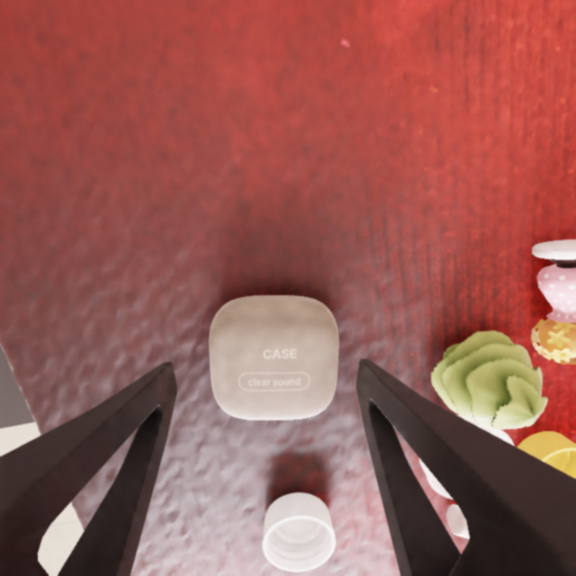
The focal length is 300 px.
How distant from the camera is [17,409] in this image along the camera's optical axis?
0.66 meters

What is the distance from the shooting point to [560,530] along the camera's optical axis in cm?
4.0

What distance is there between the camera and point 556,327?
0.12 m

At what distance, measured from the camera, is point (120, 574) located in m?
0.07

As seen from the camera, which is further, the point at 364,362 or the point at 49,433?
the point at 364,362

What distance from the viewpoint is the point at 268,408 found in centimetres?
11.2

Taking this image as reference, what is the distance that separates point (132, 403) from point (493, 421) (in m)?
0.12

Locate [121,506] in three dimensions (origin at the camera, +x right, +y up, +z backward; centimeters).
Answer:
(-4.5, -5.9, -8.0)

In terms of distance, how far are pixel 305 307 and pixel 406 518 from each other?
0.220 ft

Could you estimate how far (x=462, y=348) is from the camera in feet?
0.40

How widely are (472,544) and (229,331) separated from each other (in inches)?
3.16

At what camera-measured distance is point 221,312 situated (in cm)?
10.8

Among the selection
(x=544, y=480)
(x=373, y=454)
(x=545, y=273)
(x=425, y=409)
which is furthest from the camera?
(x=545, y=273)

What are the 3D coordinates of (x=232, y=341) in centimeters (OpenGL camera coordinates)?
(-2.0, -1.9, -10.5)

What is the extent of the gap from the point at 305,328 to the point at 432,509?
2.46 inches

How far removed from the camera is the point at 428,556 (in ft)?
0.25

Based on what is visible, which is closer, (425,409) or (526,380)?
(425,409)
